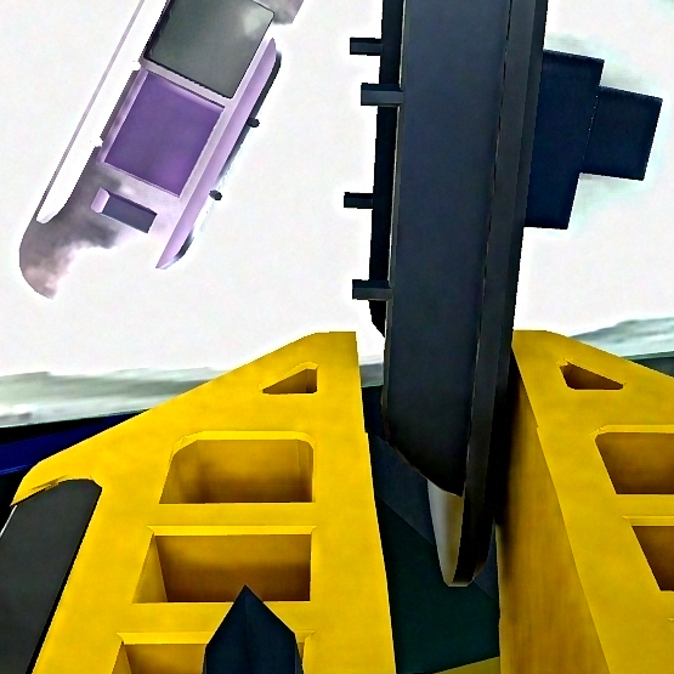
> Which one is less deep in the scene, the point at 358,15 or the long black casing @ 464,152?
The long black casing @ 464,152 is the nearer one.
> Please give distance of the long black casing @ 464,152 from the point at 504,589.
That's roughly 1.7 in.
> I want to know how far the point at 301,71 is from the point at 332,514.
That's roughly 6.9 in.
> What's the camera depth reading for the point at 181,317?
9.5 in or so.
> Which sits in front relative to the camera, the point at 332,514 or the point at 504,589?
Looks like the point at 332,514.
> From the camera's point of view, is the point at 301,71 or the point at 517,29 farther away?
The farther one is the point at 301,71.
